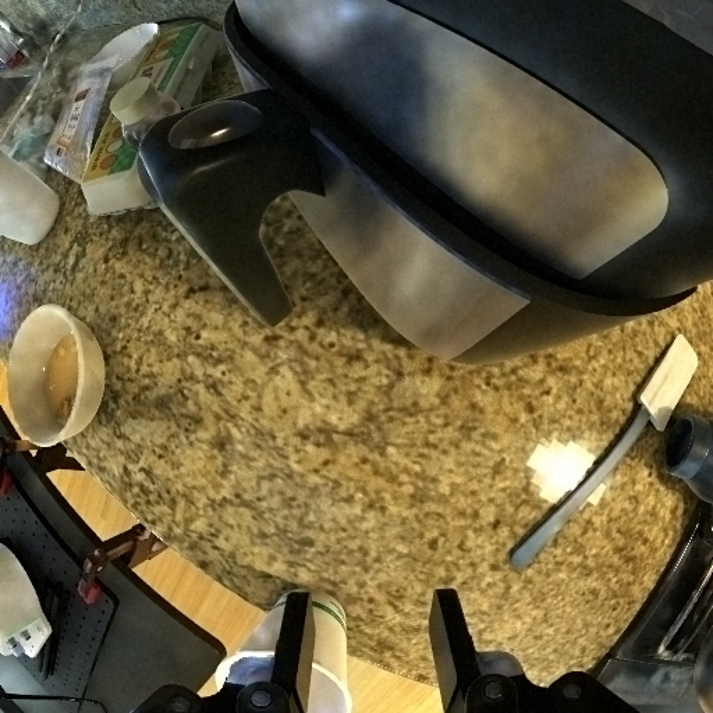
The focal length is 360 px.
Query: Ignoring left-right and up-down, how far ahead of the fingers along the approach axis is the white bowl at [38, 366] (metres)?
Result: 0.184
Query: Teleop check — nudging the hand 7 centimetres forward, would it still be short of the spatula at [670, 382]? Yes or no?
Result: yes
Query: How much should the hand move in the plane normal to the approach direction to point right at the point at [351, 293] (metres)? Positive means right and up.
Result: [-0.009, +0.109]
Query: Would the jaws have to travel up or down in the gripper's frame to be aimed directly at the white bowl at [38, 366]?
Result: up
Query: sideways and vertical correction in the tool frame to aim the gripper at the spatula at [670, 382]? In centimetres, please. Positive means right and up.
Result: [+29.4, +3.9]
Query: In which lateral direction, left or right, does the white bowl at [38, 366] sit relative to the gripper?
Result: left
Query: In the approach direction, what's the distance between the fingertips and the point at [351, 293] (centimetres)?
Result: 20.6
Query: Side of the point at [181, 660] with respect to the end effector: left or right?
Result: left
